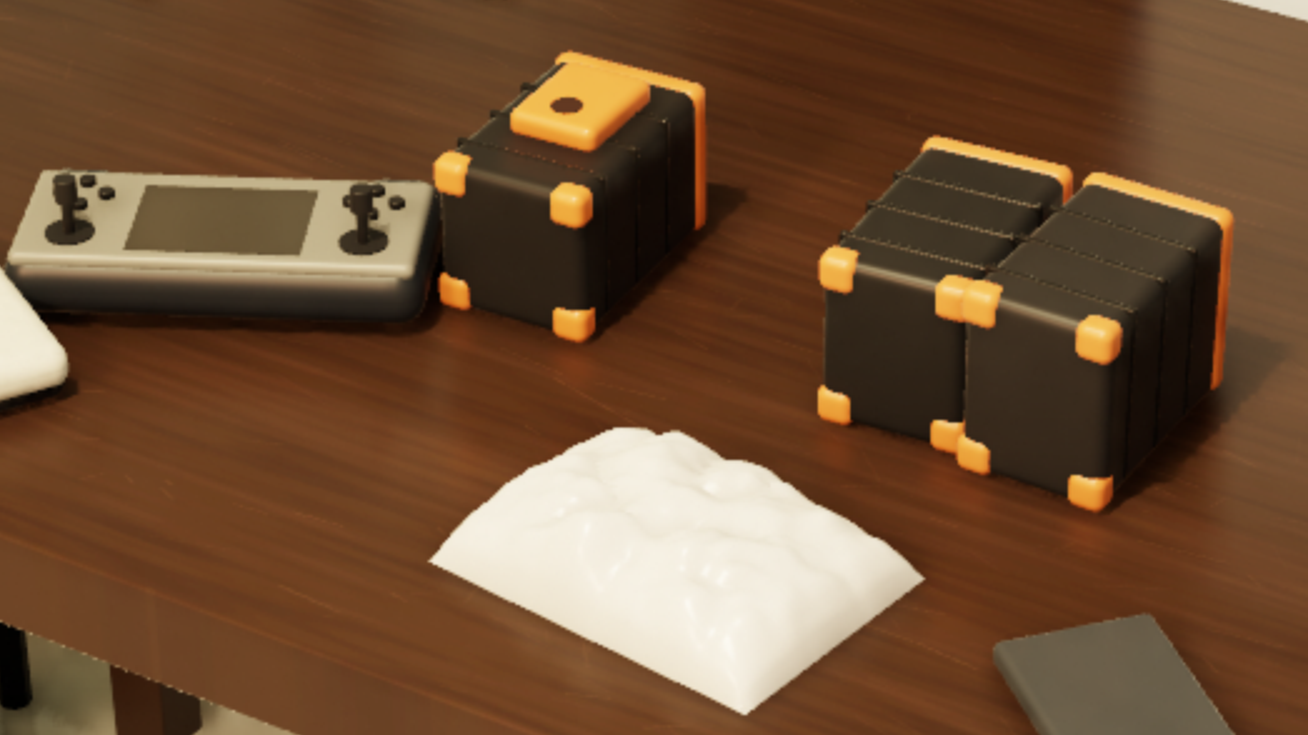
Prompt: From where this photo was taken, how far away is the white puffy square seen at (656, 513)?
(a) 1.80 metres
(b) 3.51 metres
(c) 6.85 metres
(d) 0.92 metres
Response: a

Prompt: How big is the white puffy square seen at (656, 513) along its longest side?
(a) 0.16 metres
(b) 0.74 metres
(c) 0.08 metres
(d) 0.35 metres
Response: a

